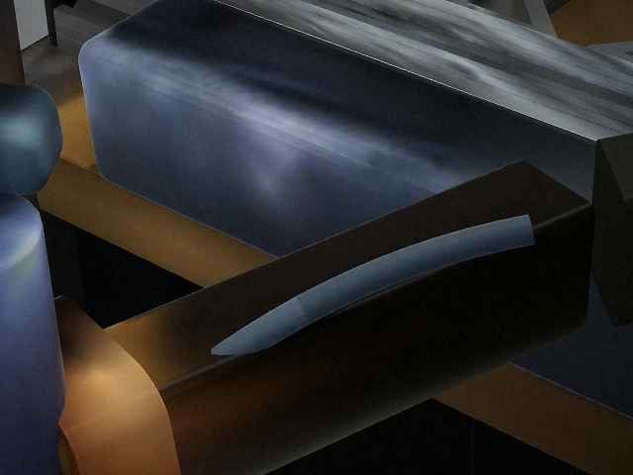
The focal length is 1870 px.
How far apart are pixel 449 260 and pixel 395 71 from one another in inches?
8.50

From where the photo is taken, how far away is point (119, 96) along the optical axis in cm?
48.4

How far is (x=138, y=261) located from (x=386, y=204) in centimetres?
12.9

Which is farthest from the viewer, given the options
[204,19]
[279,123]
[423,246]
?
[204,19]

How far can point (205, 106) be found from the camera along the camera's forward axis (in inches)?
18.31

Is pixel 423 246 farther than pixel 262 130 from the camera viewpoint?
No

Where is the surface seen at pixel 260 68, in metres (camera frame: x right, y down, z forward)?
(-0.014, -0.043, 0.473)

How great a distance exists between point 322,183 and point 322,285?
19.3 cm

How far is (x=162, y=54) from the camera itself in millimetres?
480

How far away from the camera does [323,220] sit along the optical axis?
1.500ft

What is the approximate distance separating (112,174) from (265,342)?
25.5cm

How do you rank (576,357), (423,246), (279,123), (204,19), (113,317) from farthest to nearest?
(113,317) > (204,19) > (279,123) > (576,357) > (423,246)

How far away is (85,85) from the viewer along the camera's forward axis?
492mm

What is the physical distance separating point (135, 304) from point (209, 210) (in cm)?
8.3

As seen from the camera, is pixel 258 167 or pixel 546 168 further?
pixel 258 167

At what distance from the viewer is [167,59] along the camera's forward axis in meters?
0.478

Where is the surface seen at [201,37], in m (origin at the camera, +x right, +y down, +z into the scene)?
(-0.030, -0.052, 0.486)

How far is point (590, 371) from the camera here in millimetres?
424

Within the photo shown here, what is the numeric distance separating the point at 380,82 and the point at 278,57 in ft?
0.095

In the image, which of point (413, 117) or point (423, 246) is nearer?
point (423, 246)

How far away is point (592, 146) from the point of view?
17.28 inches

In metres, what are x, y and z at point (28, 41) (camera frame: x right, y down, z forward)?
(-0.091, -0.062, 0.587)

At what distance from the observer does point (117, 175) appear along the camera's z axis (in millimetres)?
504
